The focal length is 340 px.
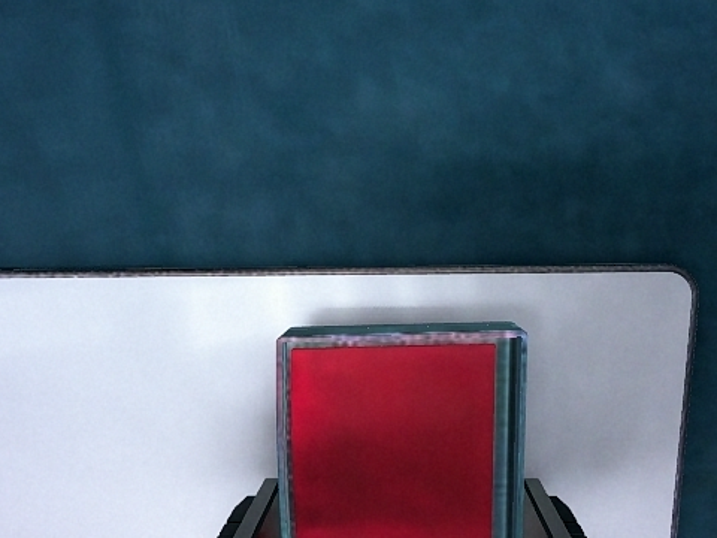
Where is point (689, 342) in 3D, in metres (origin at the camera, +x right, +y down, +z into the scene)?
(0.129, 0.029, 0.115)

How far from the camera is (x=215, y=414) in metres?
0.143

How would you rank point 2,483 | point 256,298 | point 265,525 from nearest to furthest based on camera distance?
point 265,525, point 256,298, point 2,483

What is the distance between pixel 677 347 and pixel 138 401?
0.213 meters

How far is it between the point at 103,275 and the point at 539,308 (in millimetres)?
167

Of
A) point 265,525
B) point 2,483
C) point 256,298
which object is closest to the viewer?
point 265,525

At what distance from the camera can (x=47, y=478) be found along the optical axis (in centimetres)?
15.4

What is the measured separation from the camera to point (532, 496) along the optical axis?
0.339 ft

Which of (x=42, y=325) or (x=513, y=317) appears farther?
(x=42, y=325)

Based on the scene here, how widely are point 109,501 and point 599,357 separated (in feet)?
0.675

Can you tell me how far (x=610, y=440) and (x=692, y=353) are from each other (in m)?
0.047

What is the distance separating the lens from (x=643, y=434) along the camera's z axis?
121 millimetres

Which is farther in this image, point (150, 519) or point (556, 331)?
point (150, 519)

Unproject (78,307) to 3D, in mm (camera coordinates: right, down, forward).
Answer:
(-105, 15, 145)

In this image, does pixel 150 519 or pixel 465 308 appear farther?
pixel 150 519

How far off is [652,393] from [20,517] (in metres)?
0.261

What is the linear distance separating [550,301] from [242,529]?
0.411 ft

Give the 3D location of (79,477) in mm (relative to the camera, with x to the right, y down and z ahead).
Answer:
(-110, 85, 153)

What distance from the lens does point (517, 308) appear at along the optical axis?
123mm

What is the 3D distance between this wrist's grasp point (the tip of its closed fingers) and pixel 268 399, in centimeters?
6.2

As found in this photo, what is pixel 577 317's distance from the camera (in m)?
0.120

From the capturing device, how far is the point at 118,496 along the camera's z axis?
0.497ft

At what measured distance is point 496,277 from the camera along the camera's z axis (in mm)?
123

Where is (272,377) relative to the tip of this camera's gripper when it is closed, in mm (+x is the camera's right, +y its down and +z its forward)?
(-49, -41, 12)

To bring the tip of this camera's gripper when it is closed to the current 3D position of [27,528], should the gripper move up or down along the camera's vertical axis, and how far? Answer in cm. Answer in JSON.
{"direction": "down", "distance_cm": 2.3}

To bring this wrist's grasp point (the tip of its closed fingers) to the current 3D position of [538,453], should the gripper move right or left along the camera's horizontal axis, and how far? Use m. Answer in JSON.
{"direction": "right", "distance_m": 0.056}

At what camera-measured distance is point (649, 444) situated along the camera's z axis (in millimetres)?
121
